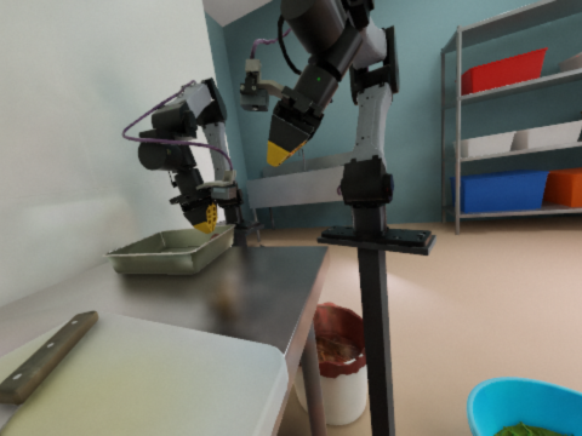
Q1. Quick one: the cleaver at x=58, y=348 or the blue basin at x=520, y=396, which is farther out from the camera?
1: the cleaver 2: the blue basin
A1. 2

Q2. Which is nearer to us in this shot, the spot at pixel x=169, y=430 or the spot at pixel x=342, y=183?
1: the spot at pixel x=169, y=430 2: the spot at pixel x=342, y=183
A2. 1

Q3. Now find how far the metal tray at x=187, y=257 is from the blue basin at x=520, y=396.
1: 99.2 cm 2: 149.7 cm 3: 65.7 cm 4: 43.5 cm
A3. 1

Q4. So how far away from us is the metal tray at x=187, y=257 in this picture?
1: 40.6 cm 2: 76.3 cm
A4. 1

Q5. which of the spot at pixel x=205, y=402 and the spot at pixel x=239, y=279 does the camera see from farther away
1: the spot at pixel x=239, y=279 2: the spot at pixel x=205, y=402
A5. 1

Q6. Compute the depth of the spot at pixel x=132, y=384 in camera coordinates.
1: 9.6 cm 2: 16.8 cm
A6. 2

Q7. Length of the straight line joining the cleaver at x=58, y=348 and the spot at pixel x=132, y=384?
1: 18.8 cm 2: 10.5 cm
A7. 2

